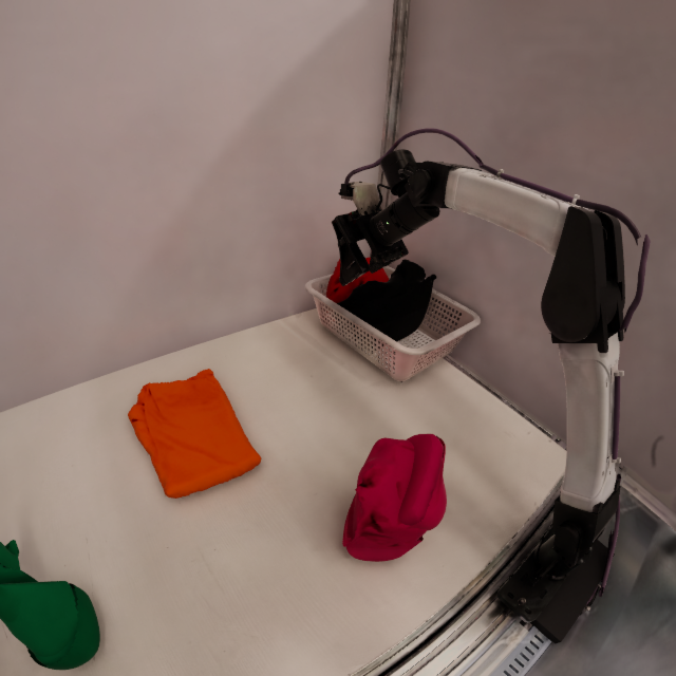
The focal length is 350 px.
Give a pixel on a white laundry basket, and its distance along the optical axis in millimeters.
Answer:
(411, 359), 648 millimeters

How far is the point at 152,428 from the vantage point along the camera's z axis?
525 millimetres

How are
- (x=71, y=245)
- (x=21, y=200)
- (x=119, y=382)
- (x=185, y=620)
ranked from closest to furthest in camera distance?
(x=185, y=620) < (x=21, y=200) < (x=71, y=245) < (x=119, y=382)

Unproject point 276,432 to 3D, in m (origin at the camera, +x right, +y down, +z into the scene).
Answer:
(-0.106, 0.162, 0.582)

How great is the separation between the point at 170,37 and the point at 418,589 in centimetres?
94.5

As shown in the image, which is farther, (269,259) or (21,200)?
(269,259)

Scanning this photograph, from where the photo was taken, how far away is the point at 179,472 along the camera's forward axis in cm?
46.3

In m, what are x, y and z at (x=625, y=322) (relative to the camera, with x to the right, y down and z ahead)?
(0.276, -0.015, 0.257)

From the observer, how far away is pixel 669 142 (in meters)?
0.307

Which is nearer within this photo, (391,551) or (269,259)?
(391,551)

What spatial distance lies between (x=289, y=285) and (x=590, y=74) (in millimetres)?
808

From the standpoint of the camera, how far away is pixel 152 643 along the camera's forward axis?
268 mm

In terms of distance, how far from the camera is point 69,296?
54.3cm

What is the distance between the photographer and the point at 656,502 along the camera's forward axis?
428 mm

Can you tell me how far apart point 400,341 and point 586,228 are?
23.51 inches

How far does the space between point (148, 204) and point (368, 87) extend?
0.559 m

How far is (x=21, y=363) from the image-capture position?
0.524 m

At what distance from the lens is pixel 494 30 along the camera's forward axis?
456 millimetres
